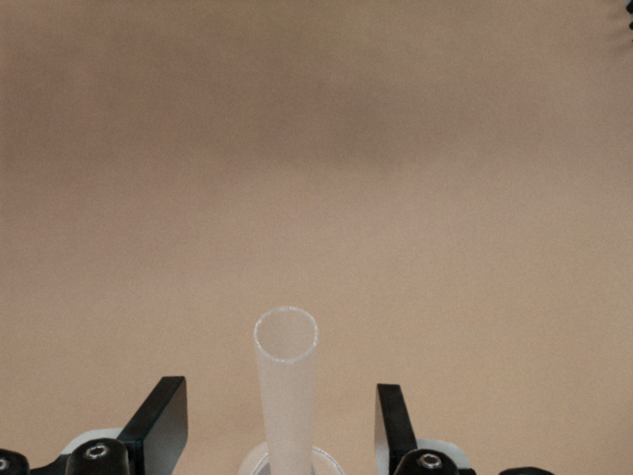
distant one of the clear test tube near 293,403, pixel 391,103 ... pixel 391,103
camera-to-pixel 339,364 distance ... 30 cm
closest to lens, pixel 414,16 or pixel 161,165 ... pixel 161,165
pixel 0,322 compared to pixel 511,28, nearer ... pixel 0,322
pixel 339,364 to the clear test tube near 293,403 dist ... 15 cm
viewer distance to pixel 479,164 ... 37 cm
